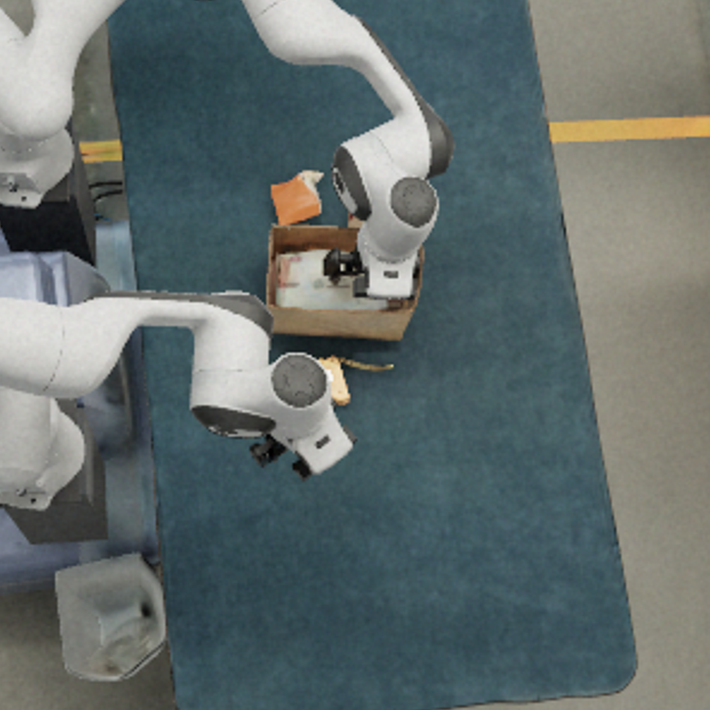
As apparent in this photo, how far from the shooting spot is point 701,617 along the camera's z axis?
11.361ft

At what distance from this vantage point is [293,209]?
2.82 m

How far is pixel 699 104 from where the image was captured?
12.358 feet

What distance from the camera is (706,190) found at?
12.183 ft

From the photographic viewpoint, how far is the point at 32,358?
2.01 m

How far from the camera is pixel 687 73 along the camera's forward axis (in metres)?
3.79

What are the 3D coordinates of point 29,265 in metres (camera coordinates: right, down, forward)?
(-0.522, -0.144, 2.769)

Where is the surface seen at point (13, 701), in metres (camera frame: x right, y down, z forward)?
(-0.668, 0.677, 3.334)

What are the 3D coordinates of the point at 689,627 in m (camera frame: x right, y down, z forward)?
(0.672, 0.547, 3.456)

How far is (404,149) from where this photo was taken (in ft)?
8.05

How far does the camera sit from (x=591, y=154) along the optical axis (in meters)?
3.72

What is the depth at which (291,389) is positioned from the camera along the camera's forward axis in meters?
2.13

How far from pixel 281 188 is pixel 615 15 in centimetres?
128.4
